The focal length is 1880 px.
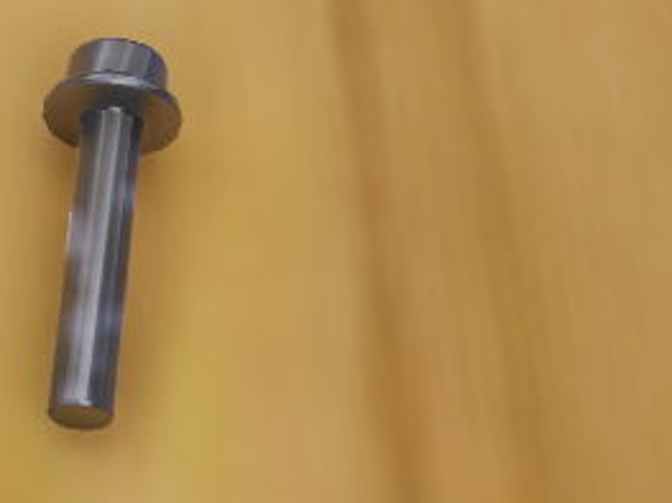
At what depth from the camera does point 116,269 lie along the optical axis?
16.3cm

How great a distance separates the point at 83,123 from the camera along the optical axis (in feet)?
0.561

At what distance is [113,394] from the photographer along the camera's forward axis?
0.520ft

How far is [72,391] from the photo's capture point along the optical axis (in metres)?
0.156

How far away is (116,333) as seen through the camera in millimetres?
161

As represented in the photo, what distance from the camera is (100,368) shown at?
6.22 inches

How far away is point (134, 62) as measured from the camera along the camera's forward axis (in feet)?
0.560

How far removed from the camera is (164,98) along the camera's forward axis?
17.0cm

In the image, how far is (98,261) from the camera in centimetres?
16.2
